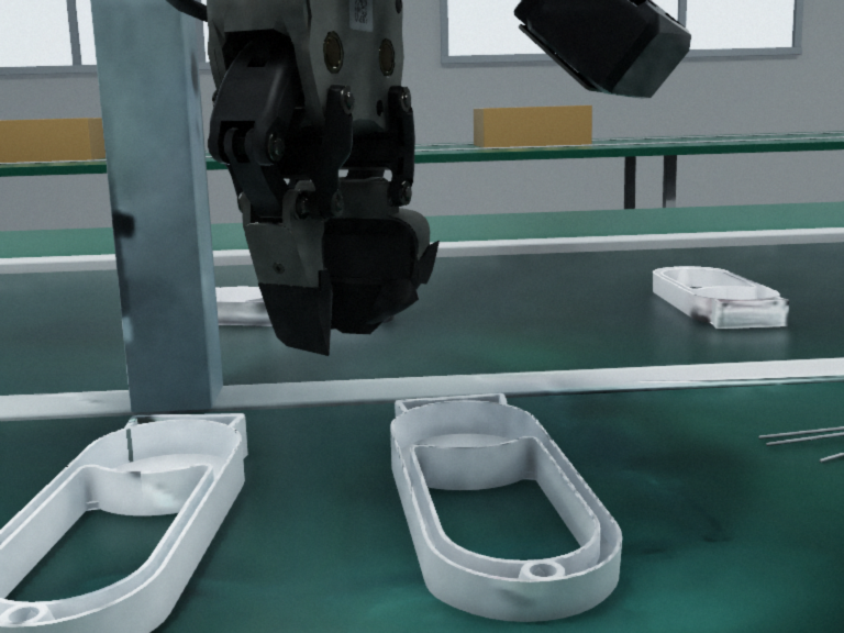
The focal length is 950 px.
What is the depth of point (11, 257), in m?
1.056
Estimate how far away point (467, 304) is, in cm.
77.0
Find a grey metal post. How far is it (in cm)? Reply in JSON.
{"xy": [170, 197], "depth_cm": 45.8}
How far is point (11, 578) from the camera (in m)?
0.303
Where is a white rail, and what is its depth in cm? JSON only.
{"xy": [697, 378], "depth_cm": 50.7}
